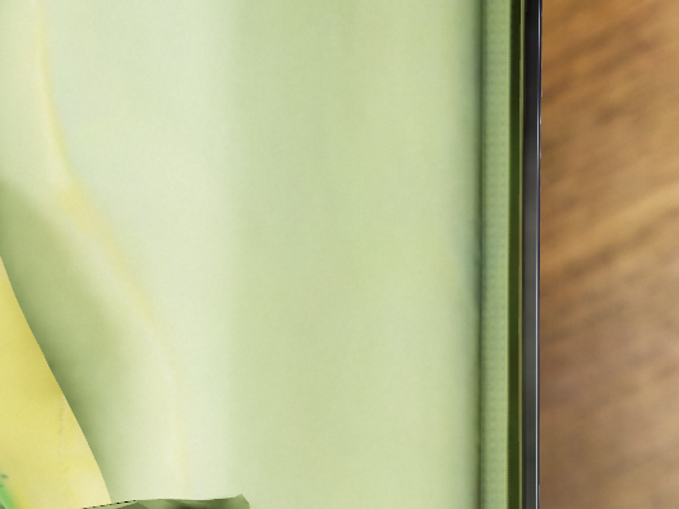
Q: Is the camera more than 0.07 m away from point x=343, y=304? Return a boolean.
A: True
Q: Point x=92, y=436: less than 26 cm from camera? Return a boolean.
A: True
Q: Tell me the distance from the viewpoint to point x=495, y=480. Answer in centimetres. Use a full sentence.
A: The depth of point x=495, y=480 is 15.1 cm.
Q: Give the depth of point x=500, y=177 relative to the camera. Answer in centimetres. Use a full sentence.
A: The depth of point x=500, y=177 is 14.5 cm.
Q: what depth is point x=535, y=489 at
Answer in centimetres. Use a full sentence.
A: The distance from the camera to point x=535, y=489 is 13.5 cm.
